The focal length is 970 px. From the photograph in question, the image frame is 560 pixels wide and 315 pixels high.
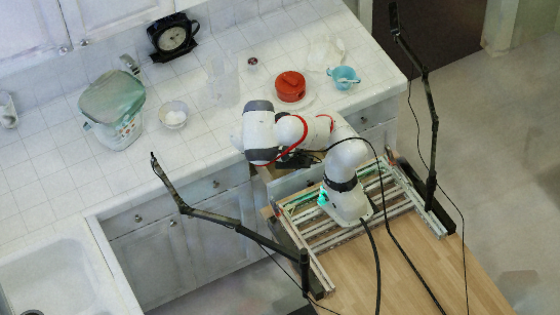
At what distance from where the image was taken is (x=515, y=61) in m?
5.191

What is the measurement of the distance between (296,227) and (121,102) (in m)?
0.800

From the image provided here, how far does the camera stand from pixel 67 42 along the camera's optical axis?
3.370 metres

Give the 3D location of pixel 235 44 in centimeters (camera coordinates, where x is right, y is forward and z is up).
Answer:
(-18.7, 407.4, 47.2)

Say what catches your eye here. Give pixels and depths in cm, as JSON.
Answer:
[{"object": "crumpled cream sheet", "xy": [332, 51], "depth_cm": 399.5}, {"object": "white jug", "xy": [6, 115], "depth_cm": 377.7}, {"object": "counter drawer", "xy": [366, 120], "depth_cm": 395.3}, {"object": "blue cup", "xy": [335, 73], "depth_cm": 389.4}, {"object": "green-lidded container", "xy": [119, 126], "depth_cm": 360.4}]

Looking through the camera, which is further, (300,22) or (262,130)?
(300,22)

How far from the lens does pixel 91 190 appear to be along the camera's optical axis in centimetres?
364.8

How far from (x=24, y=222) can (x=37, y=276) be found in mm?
207

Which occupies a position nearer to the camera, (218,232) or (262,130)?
(262,130)

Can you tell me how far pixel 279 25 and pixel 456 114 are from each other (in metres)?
1.292

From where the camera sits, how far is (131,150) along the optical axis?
12.322 feet

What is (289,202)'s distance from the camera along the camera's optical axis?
3669 mm

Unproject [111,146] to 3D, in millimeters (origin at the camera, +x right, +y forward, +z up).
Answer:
(-645, 3720, 43)

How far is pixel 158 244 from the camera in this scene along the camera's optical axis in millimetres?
3936

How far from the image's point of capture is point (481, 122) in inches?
194.77

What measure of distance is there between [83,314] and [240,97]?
3.526ft

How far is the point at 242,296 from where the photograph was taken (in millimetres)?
4403

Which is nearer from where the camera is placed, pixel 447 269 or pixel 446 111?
pixel 447 269
